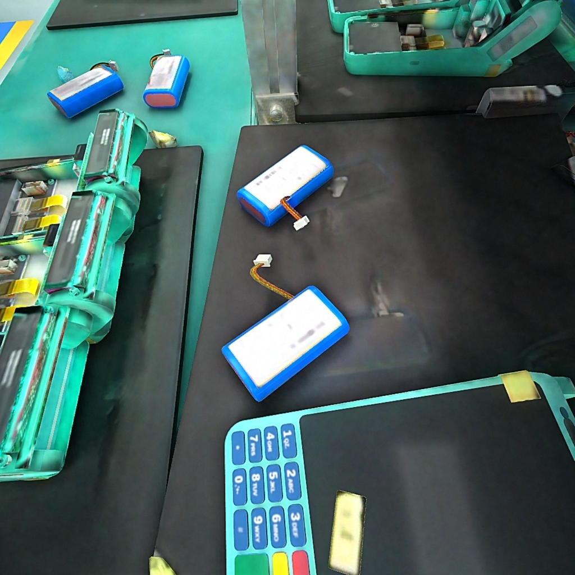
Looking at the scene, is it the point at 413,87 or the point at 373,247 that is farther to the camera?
the point at 413,87

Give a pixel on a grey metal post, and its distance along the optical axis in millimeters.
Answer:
(276, 36), 269 millimeters

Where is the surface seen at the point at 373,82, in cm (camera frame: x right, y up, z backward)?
(8.1, 19.4, -32.3)

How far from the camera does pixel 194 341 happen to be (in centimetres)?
23.0

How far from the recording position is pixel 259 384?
178 millimetres

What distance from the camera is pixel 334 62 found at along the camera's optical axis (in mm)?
343

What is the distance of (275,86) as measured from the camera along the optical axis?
305mm

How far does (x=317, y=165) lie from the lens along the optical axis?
0.252m

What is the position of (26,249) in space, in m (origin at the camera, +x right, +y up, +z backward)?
(-0.188, 0.027, -0.247)

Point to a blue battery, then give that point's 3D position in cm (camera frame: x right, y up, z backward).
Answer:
(306, 172), at (1.4, 8.3, -24.9)

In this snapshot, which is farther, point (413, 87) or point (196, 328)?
point (413, 87)

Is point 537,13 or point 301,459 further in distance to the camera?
point 537,13

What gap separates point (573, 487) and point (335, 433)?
0.086 m

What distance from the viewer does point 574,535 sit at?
0.381 feet

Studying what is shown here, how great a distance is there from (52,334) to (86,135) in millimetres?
261

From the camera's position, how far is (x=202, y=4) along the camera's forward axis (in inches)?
18.04

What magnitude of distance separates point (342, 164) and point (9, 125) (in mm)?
348

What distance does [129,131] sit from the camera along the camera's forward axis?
240mm

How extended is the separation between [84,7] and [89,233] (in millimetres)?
481

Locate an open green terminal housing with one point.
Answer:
(473,33)
